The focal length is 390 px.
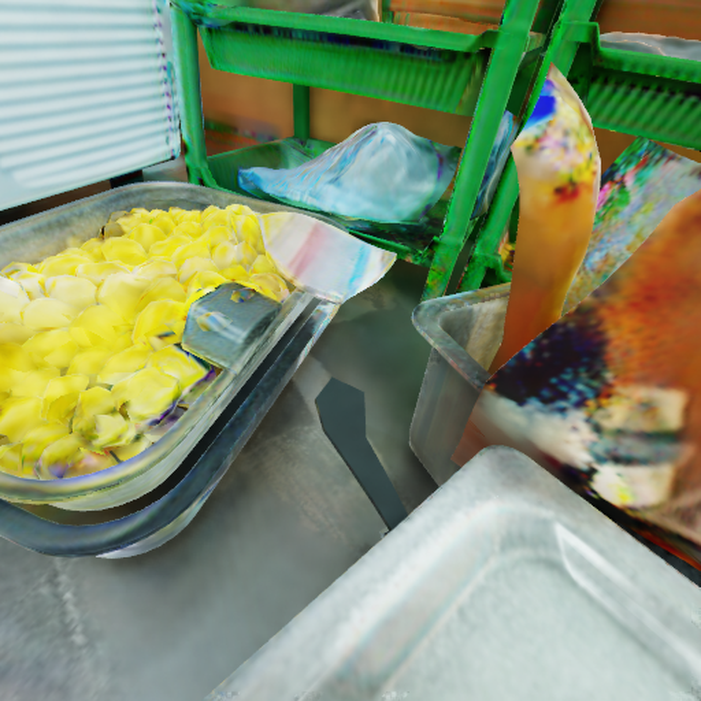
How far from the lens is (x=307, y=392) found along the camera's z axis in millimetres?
271

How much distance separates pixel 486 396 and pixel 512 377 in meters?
0.01

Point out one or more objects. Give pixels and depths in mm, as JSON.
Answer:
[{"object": "dark grey utensil", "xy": [341, 426], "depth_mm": 107}, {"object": "pale blue bag", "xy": [388, 166], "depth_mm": 300}, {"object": "striped packet", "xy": [319, 270], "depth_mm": 245}, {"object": "scoop", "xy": [215, 344], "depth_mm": 198}]

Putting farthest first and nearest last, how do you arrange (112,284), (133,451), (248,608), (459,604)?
(112,284) → (133,451) → (248,608) → (459,604)

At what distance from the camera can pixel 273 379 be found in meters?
0.20

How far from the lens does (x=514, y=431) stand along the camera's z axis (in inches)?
5.11

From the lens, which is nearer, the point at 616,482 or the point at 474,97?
the point at 616,482

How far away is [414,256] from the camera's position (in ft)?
1.11

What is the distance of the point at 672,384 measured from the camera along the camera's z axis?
0.319 ft

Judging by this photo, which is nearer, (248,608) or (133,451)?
(248,608)

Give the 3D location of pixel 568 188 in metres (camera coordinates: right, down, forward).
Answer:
(0.063, -0.047, 0.113)

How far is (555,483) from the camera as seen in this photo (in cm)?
11.0

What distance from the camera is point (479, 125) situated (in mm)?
273

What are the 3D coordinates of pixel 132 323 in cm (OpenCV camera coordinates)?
(-13.4, -1.6, 24.1)

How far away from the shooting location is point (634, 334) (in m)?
0.10

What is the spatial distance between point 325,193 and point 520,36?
0.17 m

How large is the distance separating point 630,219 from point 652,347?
0.10 metres

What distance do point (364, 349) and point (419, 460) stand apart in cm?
10.5
